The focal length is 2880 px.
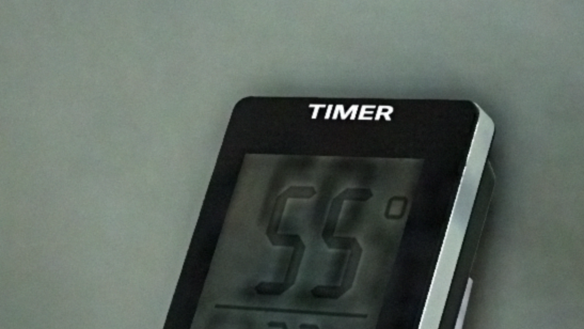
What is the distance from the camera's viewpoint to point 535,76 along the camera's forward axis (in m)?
0.567

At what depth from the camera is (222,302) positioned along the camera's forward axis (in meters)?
0.568

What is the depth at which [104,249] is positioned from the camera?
0.644m

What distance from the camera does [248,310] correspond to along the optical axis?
564 millimetres

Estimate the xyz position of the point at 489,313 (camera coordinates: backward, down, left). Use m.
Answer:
(-0.587, 0.030, -0.040)

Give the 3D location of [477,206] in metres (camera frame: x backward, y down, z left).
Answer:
(-0.567, 0.008, -0.037)

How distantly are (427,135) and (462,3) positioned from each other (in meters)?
0.029

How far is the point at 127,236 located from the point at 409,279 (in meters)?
0.109

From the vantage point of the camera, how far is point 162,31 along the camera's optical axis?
0.619m

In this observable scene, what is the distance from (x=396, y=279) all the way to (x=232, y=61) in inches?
3.20

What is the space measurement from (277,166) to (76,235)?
0.085 metres

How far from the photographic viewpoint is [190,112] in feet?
2.033

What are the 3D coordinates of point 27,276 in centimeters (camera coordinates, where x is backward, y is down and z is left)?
(-65.9, 2.6, 6.1)

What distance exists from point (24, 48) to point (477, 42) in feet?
0.392

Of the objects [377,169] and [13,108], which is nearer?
[377,169]

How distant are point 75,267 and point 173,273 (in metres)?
0.028

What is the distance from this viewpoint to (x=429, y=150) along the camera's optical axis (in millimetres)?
560

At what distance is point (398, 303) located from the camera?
1.792ft

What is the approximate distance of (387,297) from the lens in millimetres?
548
